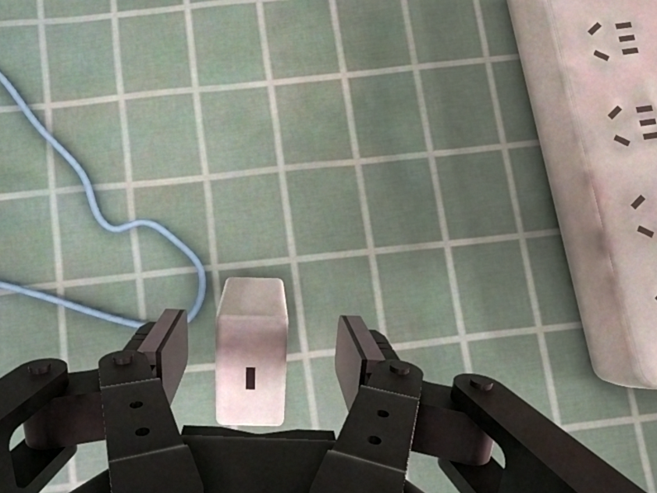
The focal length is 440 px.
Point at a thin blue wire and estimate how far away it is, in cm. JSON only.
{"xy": [42, 131], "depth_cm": 22.1}
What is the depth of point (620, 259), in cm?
19.1
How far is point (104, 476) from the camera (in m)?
0.075
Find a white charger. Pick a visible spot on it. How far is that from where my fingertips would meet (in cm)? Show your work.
Where the fingertips would meet: pixel (262, 341), depth ~ 15.5 cm
White charger: pixel (250, 353), depth ~ 15.5 cm
Forward = object depth - fingertip depth = 15.5 - 15.5 = 0.0 cm
Right of the fingertips ~ -0.4 cm
Down from the fingertips ~ 0.4 cm
Straight-line distance = sqrt(forward**2 + right**2 + down**2) = sqrt(0.0**2 + (-0.4)**2 + 0.4**2) = 0.6 cm
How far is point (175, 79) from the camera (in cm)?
22.9
